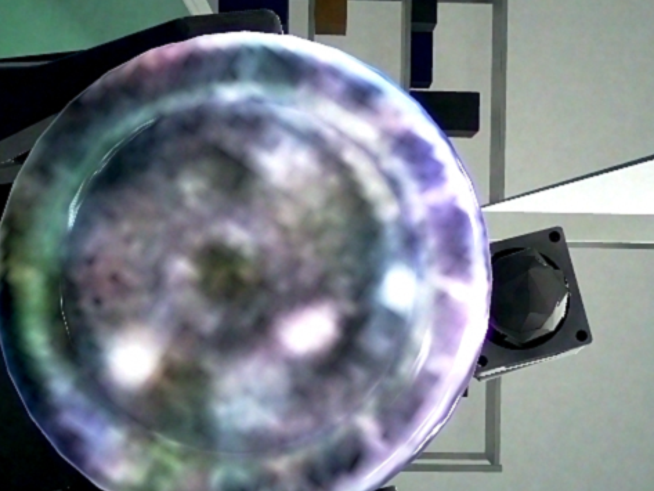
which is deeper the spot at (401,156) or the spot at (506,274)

The spot at (506,274).

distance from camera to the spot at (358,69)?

7.9 in.

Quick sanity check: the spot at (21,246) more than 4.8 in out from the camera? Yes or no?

Yes.

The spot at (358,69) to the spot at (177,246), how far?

1.3 in.

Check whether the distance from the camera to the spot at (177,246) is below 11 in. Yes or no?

Yes.

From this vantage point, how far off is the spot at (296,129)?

7.9 in.

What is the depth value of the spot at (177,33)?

8.0 in.

